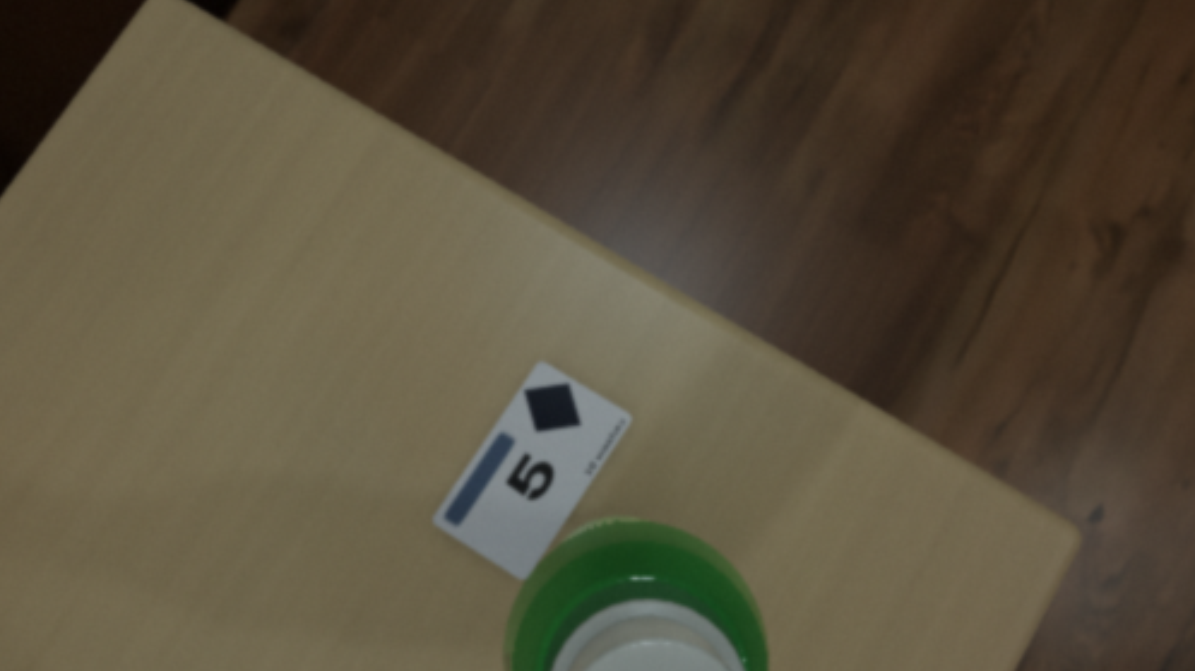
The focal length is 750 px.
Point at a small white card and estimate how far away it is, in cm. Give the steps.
Position in the image: (575, 429)
Endpoints: (476, 553), (586, 387)
Size in pixels = √((586 − 476)² + (553 − 387)²) = 199 px
True size ≈ 8.6 cm
Distance from the camera = focal length × true size ÷ size in pixels = 750 × 8.6 ÷ 199 = 32.4 cm
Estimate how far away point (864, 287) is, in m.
0.794
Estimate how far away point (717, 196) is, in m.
0.807
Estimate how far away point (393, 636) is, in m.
0.319
